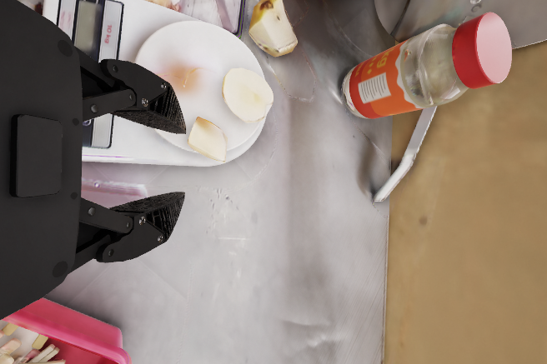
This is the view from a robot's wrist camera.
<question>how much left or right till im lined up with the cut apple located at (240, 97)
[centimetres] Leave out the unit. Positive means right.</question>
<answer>+4.4</answer>
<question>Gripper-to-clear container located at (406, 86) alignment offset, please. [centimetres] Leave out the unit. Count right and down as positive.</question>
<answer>(+24.2, -9.7)</answer>
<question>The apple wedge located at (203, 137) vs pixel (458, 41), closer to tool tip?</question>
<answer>apple wedge located at (203, 137)</answer>
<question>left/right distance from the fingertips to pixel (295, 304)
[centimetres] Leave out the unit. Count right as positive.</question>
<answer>+10.7</answer>
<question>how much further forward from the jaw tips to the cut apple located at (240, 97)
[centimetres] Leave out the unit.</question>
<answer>4.6</answer>
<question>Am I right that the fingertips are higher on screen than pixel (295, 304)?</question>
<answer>yes</answer>
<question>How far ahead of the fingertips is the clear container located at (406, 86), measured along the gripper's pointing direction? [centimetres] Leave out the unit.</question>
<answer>10.5</answer>
